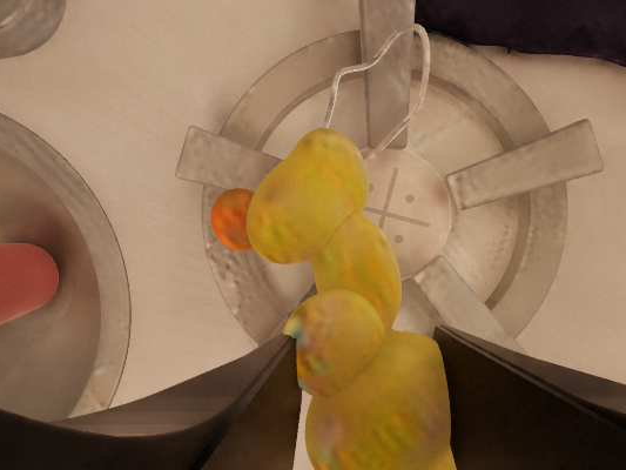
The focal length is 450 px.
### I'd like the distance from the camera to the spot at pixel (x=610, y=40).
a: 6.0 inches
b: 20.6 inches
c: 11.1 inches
a

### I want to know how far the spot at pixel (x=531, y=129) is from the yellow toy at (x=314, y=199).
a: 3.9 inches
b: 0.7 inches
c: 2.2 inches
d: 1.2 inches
a

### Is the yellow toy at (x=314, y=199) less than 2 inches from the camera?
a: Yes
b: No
b

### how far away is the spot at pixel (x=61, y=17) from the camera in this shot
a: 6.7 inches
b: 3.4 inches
a

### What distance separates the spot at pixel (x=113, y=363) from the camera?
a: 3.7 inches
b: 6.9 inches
b

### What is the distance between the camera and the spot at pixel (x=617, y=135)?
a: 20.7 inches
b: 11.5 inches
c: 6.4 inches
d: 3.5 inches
c

